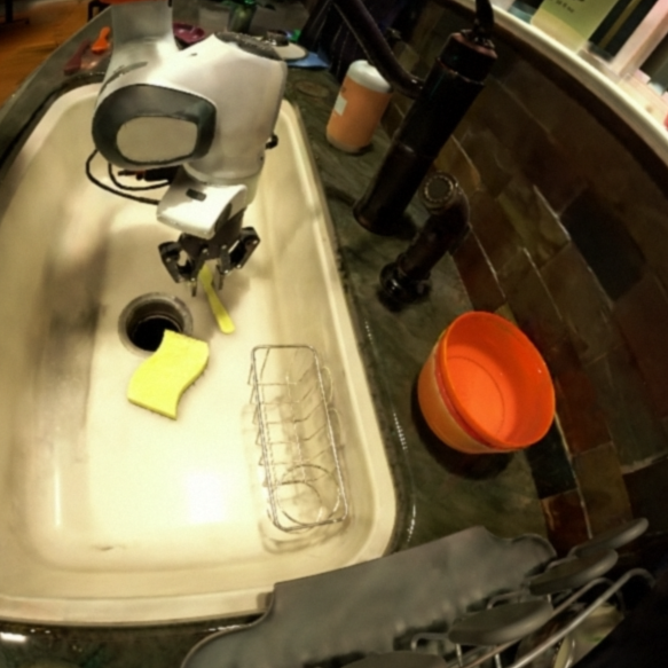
Q1. Which one is more in the foreground, the grey dish rack at (595, 559) or the silver wire sink caddy at (331, 414)? Answer in a sentence.
A1. That would be the grey dish rack.

Q2. what's the real distance the silver wire sink caddy at (331, 414) to the faucet spout at (370, 29)
Tell me briefly.
A2. Straight line: 365 millimeters.

Q3. If you stretched a string from the orange bowl at (501, 375) straight to the grey dish rack at (595, 559), how long would it be? Answer in a sentence.
A3. The distance is about 214 millimeters.

Q4. depth from camera for point (283, 300)
Tell me briefly.
A4. Roughly 517 millimeters.

Q5. Is it more than 200 millimeters from the camera to the faucet spout at (370, 29)? (yes/no)
A5. Yes.

Q6. Looking at this photo, is the orange bowl at (501, 375) farther from the camera than the yellow sponge at (166, 392)? (yes/no)
A6. No.

Q7. how far away is point (406, 293) from the yellow sponge at (166, 392)
Tell me briefly.
A7. Close to 314 millimeters.

